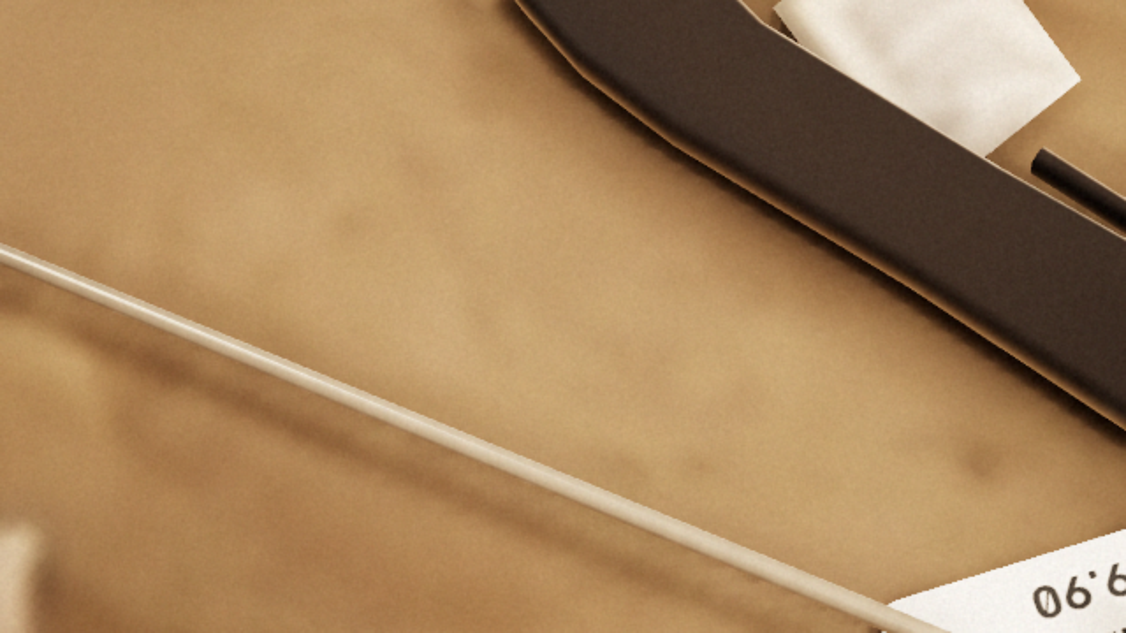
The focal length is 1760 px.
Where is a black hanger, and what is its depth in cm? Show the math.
Pixel: (1012, 240)
Edges: (812, 228), (892, 102)
Apparent span = sqrt((892 - 812)**2 + (228 - 102)**2) = 149 px
Physical span ~ 2.1 cm
Depth = focal length * physical span / apparent span = 1760 * 2.1 / 149 = 24.8 cm
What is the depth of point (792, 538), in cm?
25.3
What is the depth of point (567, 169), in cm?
27.7
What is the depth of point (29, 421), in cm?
28.2
